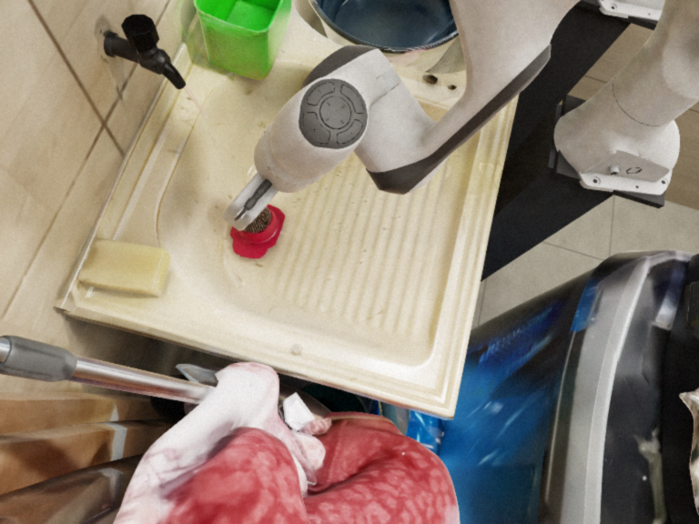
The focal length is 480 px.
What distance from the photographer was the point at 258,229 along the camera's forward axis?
2.905 feet

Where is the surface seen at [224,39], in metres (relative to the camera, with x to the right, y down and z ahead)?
(-0.192, -0.341, 0.729)

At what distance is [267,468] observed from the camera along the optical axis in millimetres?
419

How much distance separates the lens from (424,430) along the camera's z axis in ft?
3.98

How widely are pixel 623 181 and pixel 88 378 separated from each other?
863mm

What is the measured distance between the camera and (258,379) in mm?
520

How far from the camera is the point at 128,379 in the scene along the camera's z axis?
0.37 metres

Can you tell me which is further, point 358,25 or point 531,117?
point 531,117

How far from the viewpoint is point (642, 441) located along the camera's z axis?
69.4cm

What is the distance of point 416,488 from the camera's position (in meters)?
0.58

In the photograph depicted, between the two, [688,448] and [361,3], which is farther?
[361,3]

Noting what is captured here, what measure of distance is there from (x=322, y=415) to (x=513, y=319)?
548 millimetres

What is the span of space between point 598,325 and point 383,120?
0.50 meters

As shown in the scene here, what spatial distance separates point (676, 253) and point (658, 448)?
316 millimetres

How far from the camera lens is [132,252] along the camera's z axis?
64.9 centimetres

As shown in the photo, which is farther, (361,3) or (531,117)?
(531,117)

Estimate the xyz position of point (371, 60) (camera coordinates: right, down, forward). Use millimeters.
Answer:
(25, -222, 524)
